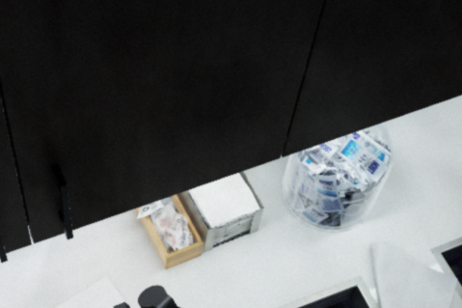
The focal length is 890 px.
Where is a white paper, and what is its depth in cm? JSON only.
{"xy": [418, 305], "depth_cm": 194.7}
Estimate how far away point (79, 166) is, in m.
1.21
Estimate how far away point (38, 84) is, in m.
1.02
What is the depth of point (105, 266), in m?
1.99
